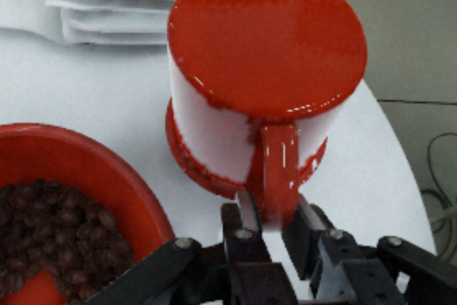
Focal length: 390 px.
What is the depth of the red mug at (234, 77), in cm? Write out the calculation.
Actual span ≈ 6.9 cm
Edge pixels: (167, 44), (332, 126)
Span in pixels = √((332 − 167)² + (126 − 44)²) = 184 px
Distance = focal length × actual span ÷ span in pixels = 390 × 6.9 ÷ 184 = 14.6 cm
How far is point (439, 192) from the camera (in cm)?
96.0
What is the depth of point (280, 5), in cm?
14.2
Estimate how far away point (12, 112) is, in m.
0.25
